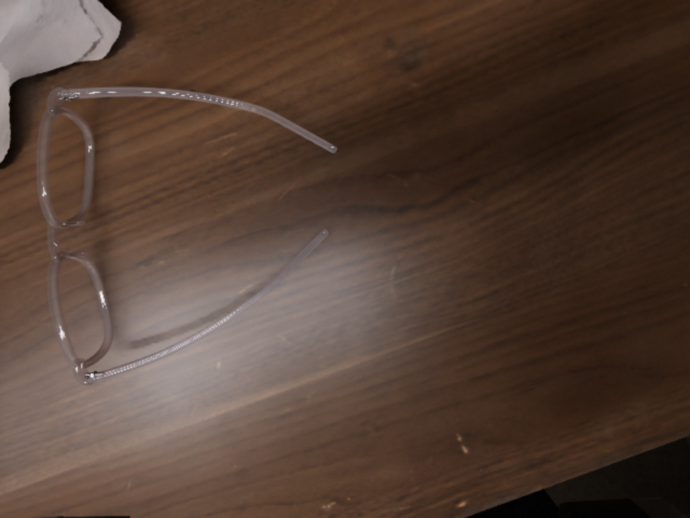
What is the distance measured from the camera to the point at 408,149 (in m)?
0.32

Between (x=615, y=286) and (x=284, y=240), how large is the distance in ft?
0.63

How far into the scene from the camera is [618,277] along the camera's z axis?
0.32 meters

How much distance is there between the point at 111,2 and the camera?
308mm

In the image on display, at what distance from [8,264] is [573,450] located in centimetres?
34.2

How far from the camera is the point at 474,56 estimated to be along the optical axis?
31.2 cm

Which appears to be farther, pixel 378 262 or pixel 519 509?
pixel 519 509

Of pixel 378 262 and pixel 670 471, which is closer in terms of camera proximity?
pixel 378 262

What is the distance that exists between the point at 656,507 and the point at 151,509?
0.31 m

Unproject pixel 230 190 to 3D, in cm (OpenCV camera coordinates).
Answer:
(-6.5, -3.9, 31.6)

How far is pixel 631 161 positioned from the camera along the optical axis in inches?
12.48

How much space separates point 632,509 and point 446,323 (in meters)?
0.24

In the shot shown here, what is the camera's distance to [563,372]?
1.064 ft

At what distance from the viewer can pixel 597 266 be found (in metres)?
0.32

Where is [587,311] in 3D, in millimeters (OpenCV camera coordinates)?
(139, 30, 322)

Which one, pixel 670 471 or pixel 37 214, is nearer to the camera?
pixel 37 214

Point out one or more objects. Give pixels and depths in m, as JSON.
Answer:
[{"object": "clear glasses", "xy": [56, 133], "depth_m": 0.279}]

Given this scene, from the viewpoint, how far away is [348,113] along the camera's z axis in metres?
0.31
